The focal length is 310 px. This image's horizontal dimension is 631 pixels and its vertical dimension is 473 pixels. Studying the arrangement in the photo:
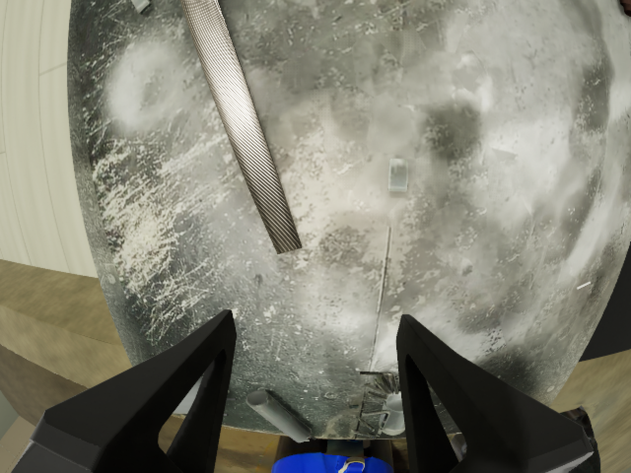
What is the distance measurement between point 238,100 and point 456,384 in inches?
6.84

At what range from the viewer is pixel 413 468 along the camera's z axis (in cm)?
7.7

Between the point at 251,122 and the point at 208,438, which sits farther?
the point at 251,122

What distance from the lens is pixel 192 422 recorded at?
8.2 centimetres

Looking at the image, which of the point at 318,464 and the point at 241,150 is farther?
the point at 318,464

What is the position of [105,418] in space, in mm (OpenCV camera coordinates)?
(-39, 34, 41)

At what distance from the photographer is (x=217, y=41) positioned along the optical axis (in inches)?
6.00

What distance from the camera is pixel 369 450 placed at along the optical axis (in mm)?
479

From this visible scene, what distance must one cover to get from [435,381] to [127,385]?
0.07 m

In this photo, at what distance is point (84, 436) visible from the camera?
3.5 cm

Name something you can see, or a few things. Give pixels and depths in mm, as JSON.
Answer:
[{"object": "small gray bent offcut", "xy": [401, 168], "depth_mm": 172}]

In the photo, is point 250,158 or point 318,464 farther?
point 318,464

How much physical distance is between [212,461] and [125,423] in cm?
5.5

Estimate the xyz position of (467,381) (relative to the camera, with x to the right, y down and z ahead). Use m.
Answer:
(0.035, 0.033, 0.060)

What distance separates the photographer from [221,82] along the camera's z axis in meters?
0.16

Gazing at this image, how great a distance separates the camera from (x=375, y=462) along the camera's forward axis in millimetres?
459

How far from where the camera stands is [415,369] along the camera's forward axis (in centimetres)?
9.5

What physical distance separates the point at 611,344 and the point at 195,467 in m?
0.54
